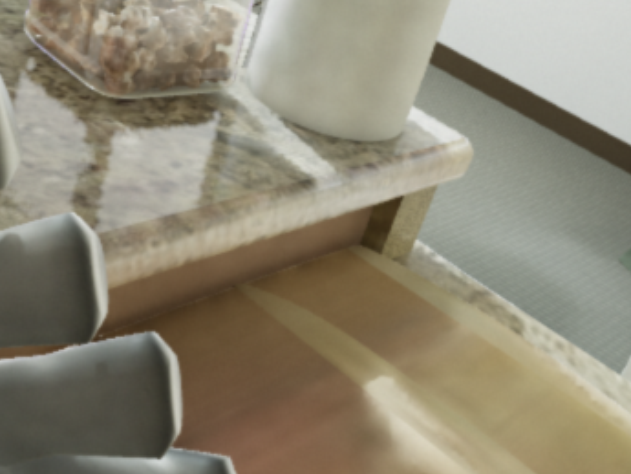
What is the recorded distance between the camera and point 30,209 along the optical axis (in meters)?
0.518

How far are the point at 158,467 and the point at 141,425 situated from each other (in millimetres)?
15

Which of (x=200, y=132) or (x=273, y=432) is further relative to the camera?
(x=200, y=132)

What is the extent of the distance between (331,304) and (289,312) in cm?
3.9

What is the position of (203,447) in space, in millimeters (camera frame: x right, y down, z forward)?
(-62, 116, 537)

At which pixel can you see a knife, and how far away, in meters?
(32, 396), 0.168 meters

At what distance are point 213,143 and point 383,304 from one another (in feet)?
0.580

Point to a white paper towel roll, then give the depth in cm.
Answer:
(339, 2), 67.7 cm

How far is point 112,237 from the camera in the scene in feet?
1.708

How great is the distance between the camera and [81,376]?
16.5 centimetres

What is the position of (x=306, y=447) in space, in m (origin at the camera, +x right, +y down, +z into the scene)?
(-0.005, 0.121, 0.562)

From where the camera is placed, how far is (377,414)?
0.608m

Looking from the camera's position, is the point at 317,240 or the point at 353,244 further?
the point at 353,244

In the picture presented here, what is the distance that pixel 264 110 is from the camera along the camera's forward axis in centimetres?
72.8

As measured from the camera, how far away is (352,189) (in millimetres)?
677

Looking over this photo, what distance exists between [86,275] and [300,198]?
0.480 metres

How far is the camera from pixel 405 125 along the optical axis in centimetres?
78.9

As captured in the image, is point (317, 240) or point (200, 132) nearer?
point (200, 132)

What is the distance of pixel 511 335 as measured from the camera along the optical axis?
29.14 inches
